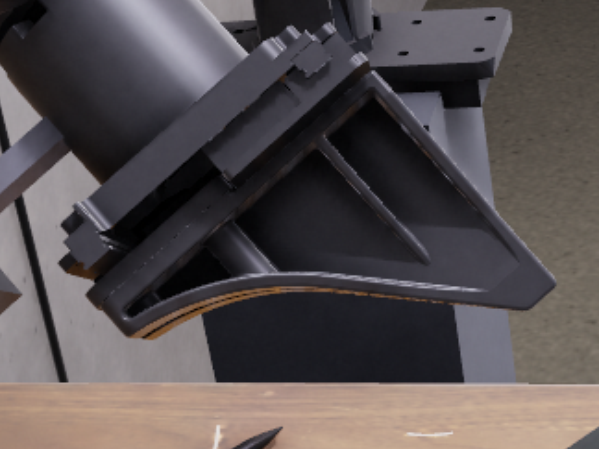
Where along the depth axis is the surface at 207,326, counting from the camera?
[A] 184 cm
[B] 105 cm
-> B
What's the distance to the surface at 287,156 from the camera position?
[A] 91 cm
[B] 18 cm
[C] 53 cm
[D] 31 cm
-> C
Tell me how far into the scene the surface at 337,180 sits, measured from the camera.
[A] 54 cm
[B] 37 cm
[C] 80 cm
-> A
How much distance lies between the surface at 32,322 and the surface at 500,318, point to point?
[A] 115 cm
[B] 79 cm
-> B
